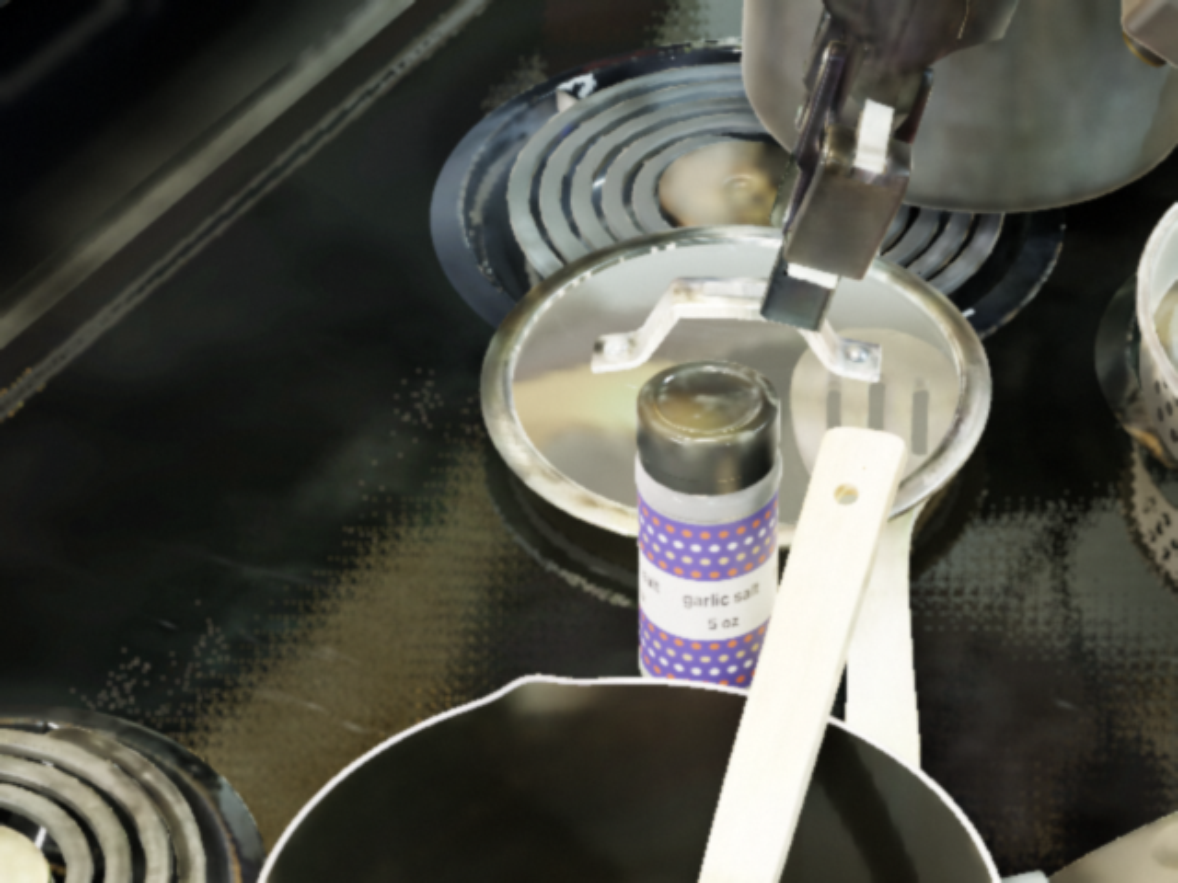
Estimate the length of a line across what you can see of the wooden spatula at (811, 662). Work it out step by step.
Real span ~ 2.4 cm
Edge pixels: (762, 648), (842, 672)
Span in the image = sqrt((842 - 762)**2 + (672 - 648)**2) = 84 px
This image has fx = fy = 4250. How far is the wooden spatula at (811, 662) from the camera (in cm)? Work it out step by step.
Distance = focal length * real span / span in the image = 4250 * 2.4 / 84 = 121.4 cm
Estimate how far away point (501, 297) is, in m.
1.543
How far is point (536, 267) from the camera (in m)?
1.550
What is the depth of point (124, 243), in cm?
157.0
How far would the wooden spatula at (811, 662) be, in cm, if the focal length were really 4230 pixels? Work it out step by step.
Distance = focal length * real span / span in the image = 4230 * 2.4 / 84 = 120.9 cm
